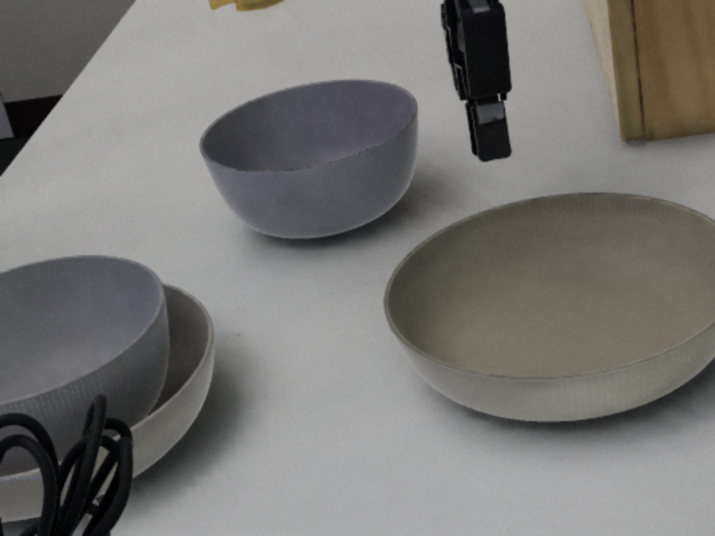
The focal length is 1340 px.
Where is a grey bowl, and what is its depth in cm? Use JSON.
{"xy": [341, 177], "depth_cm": 95.6}
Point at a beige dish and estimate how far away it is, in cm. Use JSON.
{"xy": [576, 313], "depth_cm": 85.6}
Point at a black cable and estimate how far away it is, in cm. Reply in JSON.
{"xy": [62, 517], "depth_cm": 49.7}
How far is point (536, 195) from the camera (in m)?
1.02
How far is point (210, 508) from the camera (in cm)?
74.4
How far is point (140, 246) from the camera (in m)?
1.05
